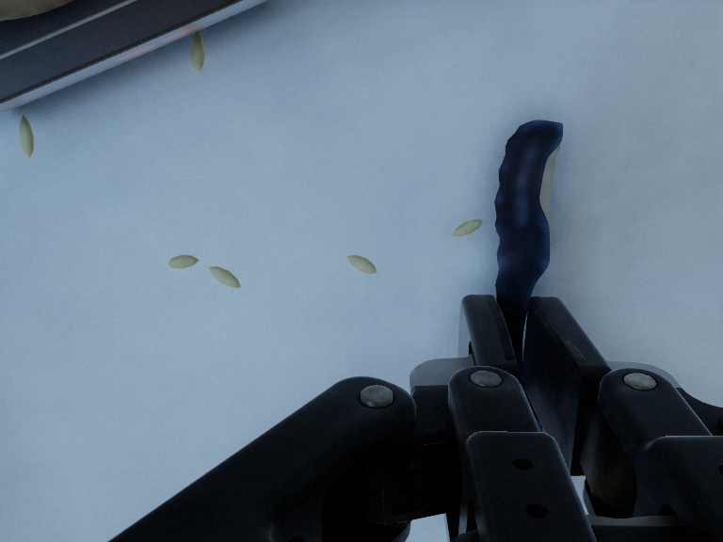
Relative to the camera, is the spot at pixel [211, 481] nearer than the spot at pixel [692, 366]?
yes
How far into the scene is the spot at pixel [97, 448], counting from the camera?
approximately 20.4 centimeters
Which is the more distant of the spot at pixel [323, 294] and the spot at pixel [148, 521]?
the spot at pixel [323, 294]
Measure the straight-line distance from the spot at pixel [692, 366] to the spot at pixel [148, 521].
approximately 15.2 centimeters
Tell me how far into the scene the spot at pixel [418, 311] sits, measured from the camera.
approximately 19.3 centimeters
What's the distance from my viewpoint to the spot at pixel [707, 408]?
approximately 12.7 centimeters
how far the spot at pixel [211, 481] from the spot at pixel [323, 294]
approximately 9.7 centimeters
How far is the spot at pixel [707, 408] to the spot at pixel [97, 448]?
approximately 15.2 centimeters
